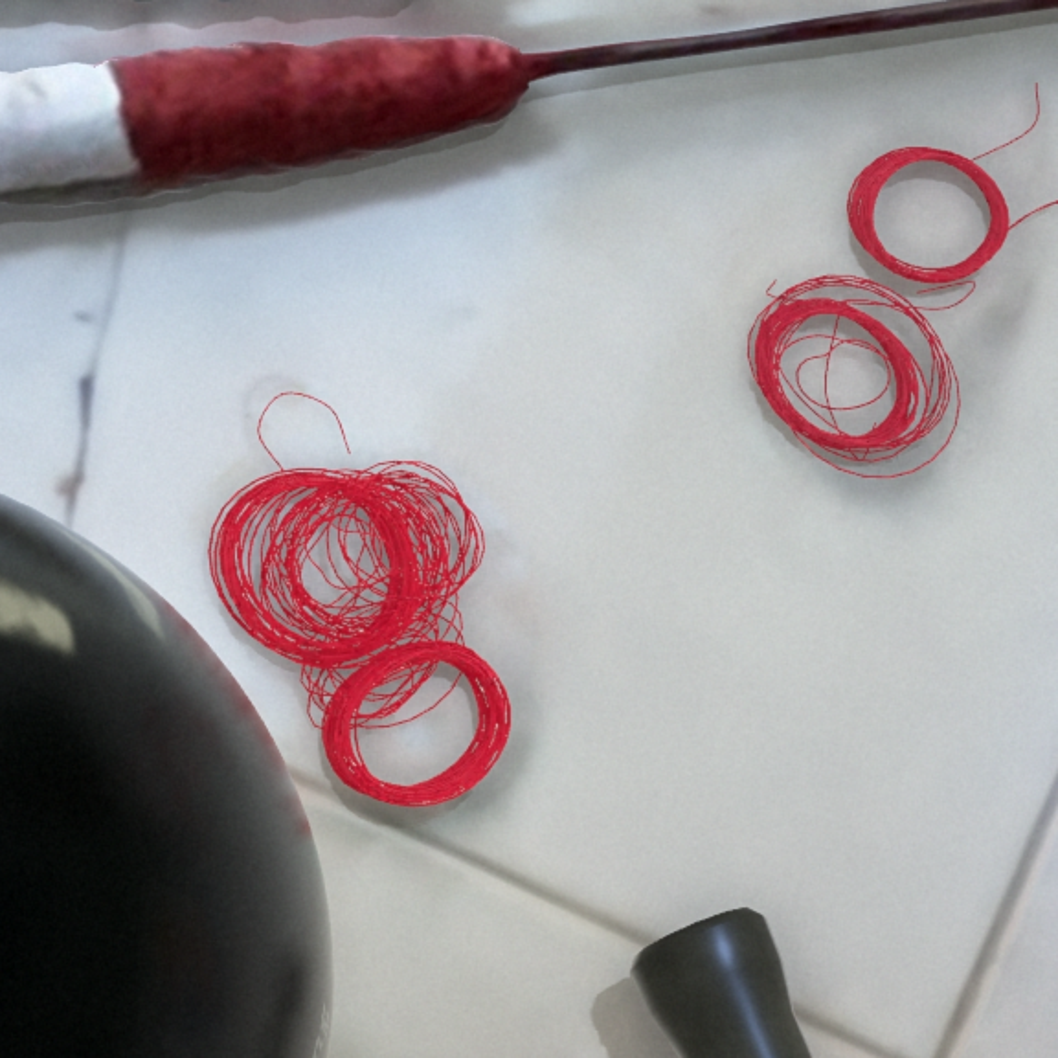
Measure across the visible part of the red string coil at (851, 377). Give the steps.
Actual size ≈ 4.7 cm
Edge pixels: (766, 400), (945, 354)
Size in pixels = √((945 − 766)² + (400 − 354)²) = 185 px
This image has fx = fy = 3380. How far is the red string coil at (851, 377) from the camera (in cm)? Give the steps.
Distance = focal length × actual size / size in pixels = 3380 × 4.7 / 185 = 85.9 cm
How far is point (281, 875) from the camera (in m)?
0.684
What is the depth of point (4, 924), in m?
0.618
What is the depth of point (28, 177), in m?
0.860
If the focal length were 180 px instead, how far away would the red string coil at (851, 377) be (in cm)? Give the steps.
Distance = focal length × actual size / size in pixels = 180 × 4.7 / 185 = 4.6 cm
